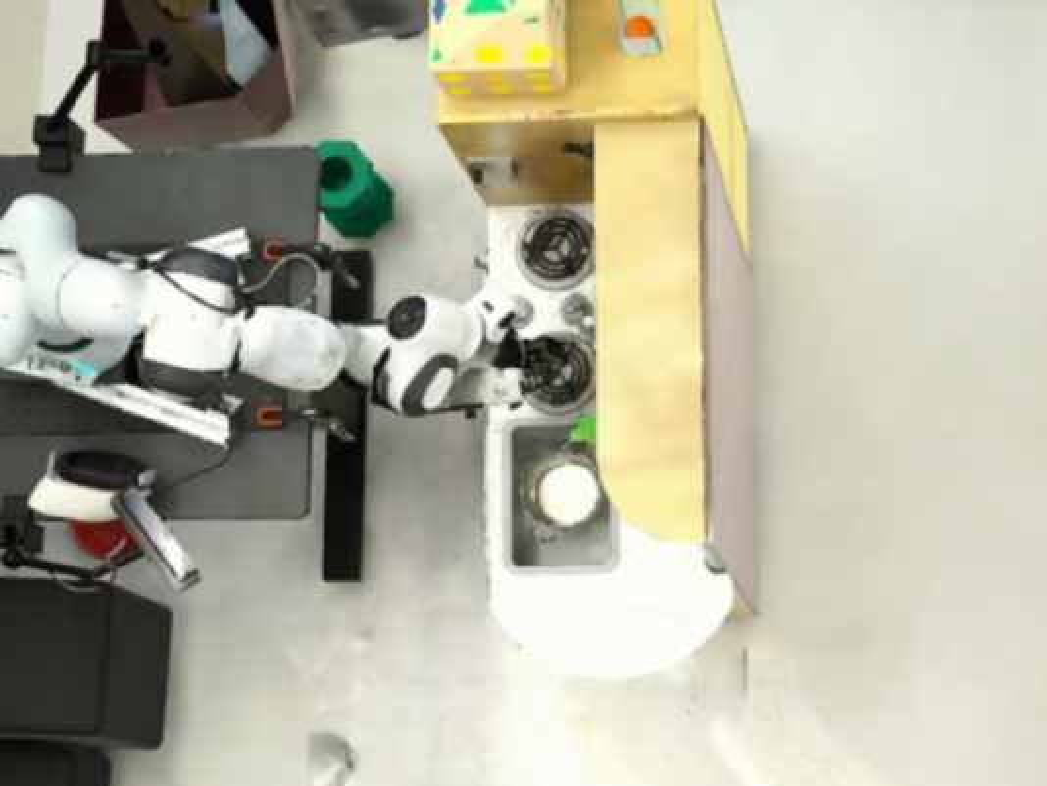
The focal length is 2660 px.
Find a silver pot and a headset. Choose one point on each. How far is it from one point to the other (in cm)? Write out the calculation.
Silver pot: at (557, 492), depth ≈ 428.6 cm
Headset: at (73, 494), depth ≈ 401.3 cm
Gap across the image ≈ 72.5 cm
Depth gap = 428.6 - 401.3 = 27.3 cm
Total distance = √(gap across the image² + depth gap²) = √(72.5² + 27.3²) = 77.5 cm
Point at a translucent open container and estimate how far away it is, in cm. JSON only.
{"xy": [634, 6], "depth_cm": 382.4}
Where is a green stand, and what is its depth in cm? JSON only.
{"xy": [348, 204], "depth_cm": 471.5}
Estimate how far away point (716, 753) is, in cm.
468.9
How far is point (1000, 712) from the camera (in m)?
4.642
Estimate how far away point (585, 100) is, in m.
3.861
